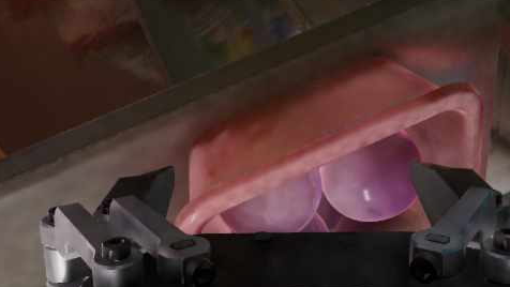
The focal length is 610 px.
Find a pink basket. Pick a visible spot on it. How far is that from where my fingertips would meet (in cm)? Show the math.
Where the fingertips would meet: pixel (291, 165), depth ≈ 23.8 cm
Pink basket: pixel (250, 161), depth ≈ 36.8 cm
Forward = object depth − fingertip depth = 36.8 − 23.8 = 13.0 cm
Right of the fingertips ≈ -2.0 cm
Down from the fingertips ≈ 0.9 cm
Total distance = √(forward² + right² + down²) = √(13.0² + (-2.0)² + 0.9²) = 13.2 cm
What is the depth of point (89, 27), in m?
0.742
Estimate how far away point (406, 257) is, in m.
0.133
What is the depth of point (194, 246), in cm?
12.5
